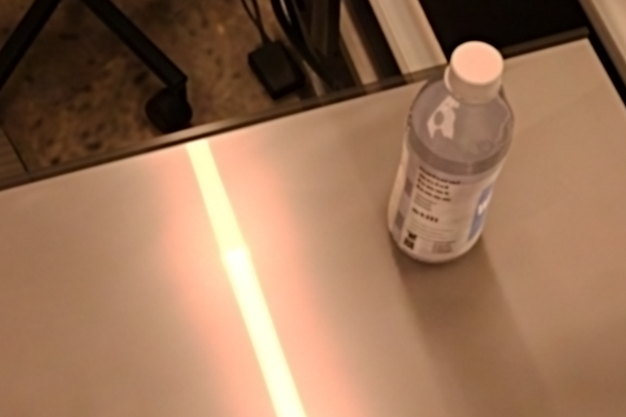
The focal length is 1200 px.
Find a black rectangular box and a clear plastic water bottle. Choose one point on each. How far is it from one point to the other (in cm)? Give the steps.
Black rectangular box: at (265, 64), depth: about 187.6 cm
Clear plastic water bottle: at (432, 230), depth: about 79.6 cm
Gap across the image: about 31.2 cm
Depth gap = 187.6 - 79.6 = 108.0 cm
Straight-line distance = sqrt(gap across the image^2 + depth gap^2) = sqrt(31.2^2 + 108.0^2) = 112.4 cm
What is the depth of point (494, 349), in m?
0.816
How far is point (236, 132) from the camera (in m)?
0.884
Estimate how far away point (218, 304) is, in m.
0.817
